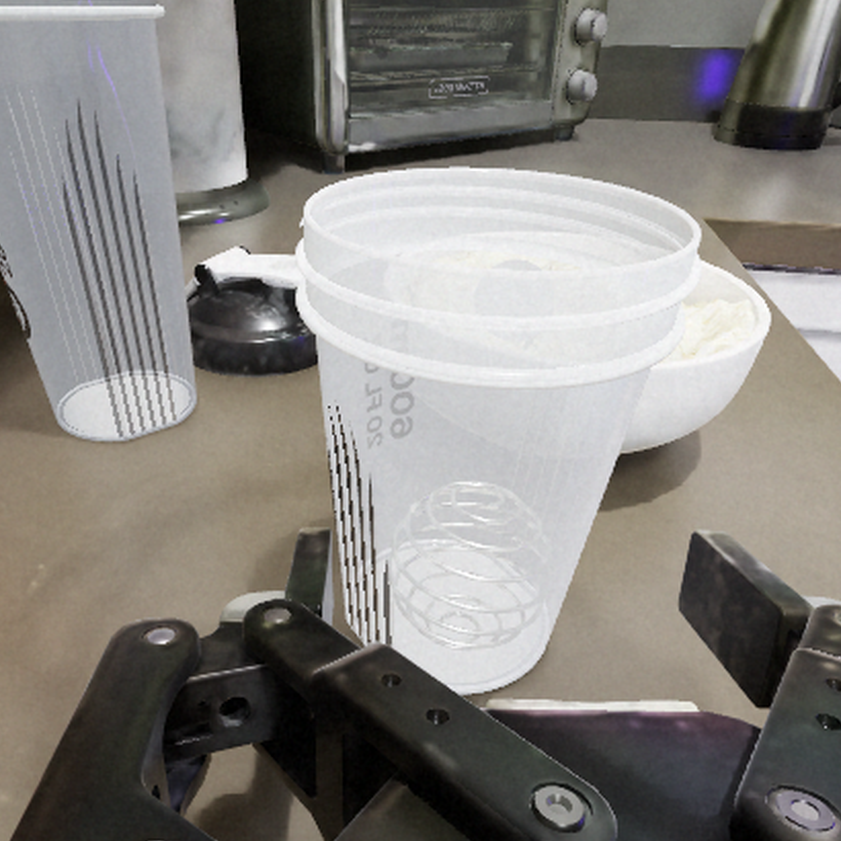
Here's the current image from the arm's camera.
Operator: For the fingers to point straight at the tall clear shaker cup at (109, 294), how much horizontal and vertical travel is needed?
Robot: 0.140 m left, then 0.051 m up
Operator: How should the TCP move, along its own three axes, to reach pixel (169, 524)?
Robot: 0.113 m left, then 0.035 m down, then 0.092 m forward
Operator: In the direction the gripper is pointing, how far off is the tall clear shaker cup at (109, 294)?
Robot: 0.131 m
